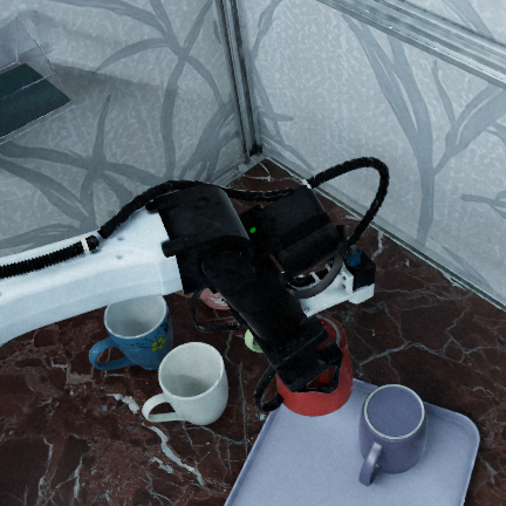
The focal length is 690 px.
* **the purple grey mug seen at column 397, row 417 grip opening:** 8.4cm
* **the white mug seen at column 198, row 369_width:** 8.8cm
